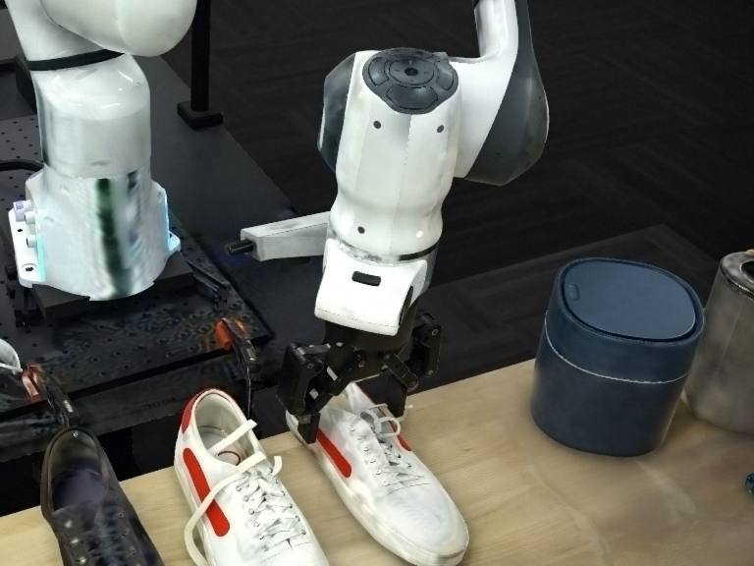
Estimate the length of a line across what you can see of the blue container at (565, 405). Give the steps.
True size ≈ 13.2 cm
Opposite edges: (532, 375), (670, 421)
Size in the image = √((670 - 532)² + (421 - 375)²) = 145 px
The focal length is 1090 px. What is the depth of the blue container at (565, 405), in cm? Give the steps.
Depth = focal length · true size / size in the image = 1090 · 13.2 / 145 = 99.2 cm
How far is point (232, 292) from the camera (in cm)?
125.1
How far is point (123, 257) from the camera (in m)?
1.16
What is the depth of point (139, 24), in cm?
94.8
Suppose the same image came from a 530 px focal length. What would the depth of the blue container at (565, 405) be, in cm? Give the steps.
Depth = focal length · true size / size in the image = 530 · 13.2 / 145 = 48.2 cm
